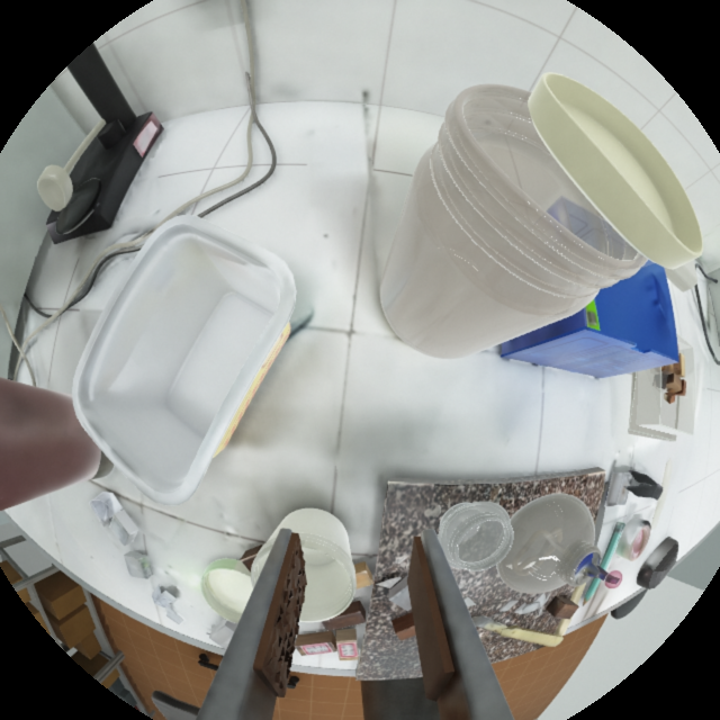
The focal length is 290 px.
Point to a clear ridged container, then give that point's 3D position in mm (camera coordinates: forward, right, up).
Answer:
(489,541), at (149, 86, -120)

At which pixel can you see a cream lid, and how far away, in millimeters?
[567,115], 40 millimeters

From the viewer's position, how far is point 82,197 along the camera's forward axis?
16.3 cm

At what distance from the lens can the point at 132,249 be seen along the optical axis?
178mm

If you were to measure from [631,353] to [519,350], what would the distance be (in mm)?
83

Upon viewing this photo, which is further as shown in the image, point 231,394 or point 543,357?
point 543,357

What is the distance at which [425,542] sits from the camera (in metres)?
0.071

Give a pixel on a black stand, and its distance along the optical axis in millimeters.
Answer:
[90,185], 165 millimeters

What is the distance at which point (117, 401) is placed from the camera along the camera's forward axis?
0.129 m

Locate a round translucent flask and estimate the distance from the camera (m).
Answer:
(552,555), 0.117 m

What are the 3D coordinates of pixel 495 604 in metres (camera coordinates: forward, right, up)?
(0.154, 0.111, -0.201)

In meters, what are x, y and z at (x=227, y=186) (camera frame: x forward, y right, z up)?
(0.207, -0.120, 0.157)

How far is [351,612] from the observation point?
0.148 metres

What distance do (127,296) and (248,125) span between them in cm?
24.6

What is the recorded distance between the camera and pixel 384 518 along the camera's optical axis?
0.164 metres

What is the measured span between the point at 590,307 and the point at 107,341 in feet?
1.161

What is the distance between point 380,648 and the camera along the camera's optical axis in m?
0.145

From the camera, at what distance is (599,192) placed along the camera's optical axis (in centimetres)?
4.7

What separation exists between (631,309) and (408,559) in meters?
0.271

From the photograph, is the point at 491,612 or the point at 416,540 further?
the point at 491,612

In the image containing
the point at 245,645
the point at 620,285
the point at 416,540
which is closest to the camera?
the point at 245,645

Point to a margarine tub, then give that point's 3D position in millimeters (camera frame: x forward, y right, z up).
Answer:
(221,306), at (191, -102, 39)
